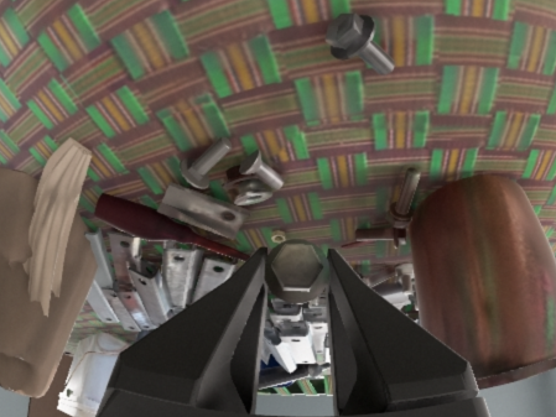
Next, the distance between the grey hex bolt at column 306, row 280 and the bracket at column 302, row 342.
Approximately 23.0 cm.

Is the grey steel bolt at column 203, row 165 farther from the camera than the bracket at column 302, row 342, or is it the other way around?
the bracket

The spot at pixel column 270, row 172 and the round copper-coloured container at column 467, row 248: which one is nearer to the camera?
The round copper-coloured container at column 467, row 248, it seems.

I want to know how far the spot at pixel column 336, row 331 is from the camera.
Depth: 9.4 cm.

For the log: distance between the spot at pixel column 504, row 298 and the grey steel bolt at column 203, row 165?
Roughly 18.8 cm.

Need the closer of the spot at pixel column 61, row 275 and the grey hex bolt at column 306, row 280 to the camera.
Looks like the grey hex bolt at column 306, row 280.

how far between the round copper-coloured container at column 467, row 248 and the spot at pixel column 61, row 275
Estimated: 30.1 cm.

